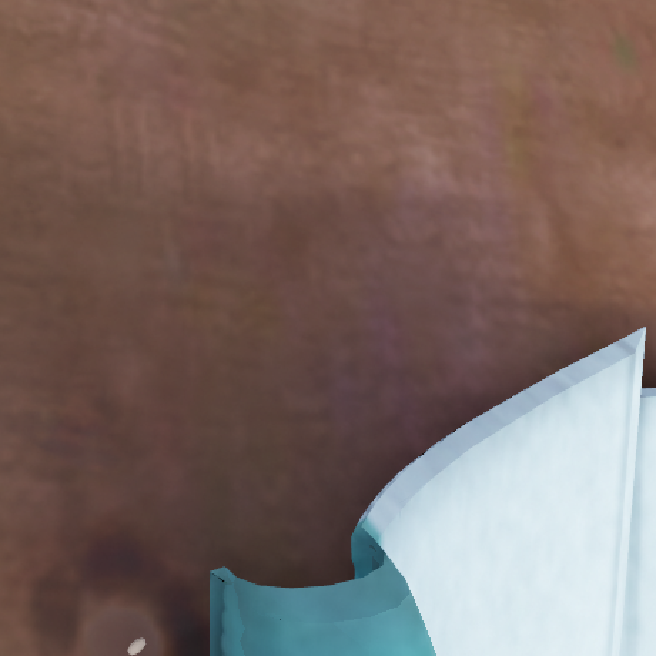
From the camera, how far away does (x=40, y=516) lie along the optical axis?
5.22 inches

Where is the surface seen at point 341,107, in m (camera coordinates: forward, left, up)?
(0.162, -0.002, 0.031)

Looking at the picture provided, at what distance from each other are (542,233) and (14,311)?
0.076 metres

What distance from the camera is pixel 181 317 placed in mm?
145

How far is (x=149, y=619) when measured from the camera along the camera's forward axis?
0.443 feet

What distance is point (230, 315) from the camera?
0.485 ft

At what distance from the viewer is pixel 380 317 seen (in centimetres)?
15.6

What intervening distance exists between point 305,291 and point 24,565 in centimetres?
5.0

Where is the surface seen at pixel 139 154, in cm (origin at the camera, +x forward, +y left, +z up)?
(14.8, 2.4, 2.2)

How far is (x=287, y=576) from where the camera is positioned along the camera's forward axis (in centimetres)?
14.3

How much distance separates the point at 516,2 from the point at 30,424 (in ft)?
0.322

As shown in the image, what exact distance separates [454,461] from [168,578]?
0.046 metres

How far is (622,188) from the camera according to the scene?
0.177 meters

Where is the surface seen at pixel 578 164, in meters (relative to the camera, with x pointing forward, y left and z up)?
(0.175, -0.036, 0.024)

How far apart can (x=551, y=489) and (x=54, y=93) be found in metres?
0.077

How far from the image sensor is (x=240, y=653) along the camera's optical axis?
0.256 ft

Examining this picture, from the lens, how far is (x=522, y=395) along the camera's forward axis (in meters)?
0.121

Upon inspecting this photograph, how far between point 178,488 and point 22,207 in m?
0.039
